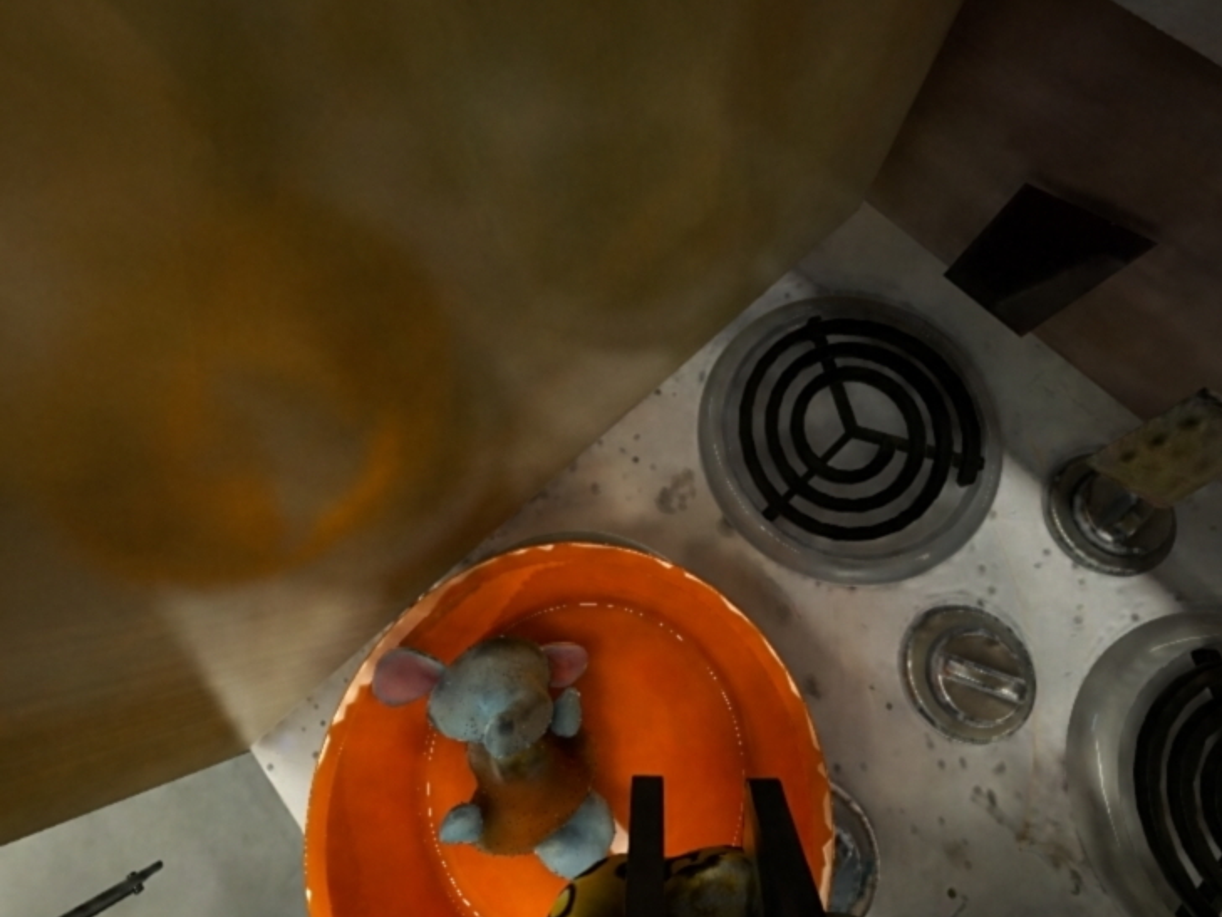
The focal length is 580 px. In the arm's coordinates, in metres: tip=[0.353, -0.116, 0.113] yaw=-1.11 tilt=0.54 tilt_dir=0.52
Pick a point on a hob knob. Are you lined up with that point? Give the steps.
Hob knob: at (957, 666)
Going straight down, the gripper lands at: (685, 709)
Error right in the picture ≈ 0.105 m
Error up in the picture ≈ 0.016 m
Picture right, in the arm's axes = (cos(yaw), sin(yaw)) = (cos(-1.11), sin(-1.11)) = (0.445, -0.896)
Picture up, in the arm's axes = (-sin(yaw), cos(yaw)) = (0.896, 0.445)
Move = error right × picture right + error up × picture up = 0.105 × (0.445, -0.896) + 0.016 × (0.896, 0.445) = (0.061, -0.087) m
Target = tip + move = (0.353, -0.116) + (0.061, -0.087) = (0.414, -0.203) m
Length of the move = √(0.061² + (-0.087)²) = 0.106 m
Lined up (within 0.02 m)? 0.106 ≥ 0.02, so no
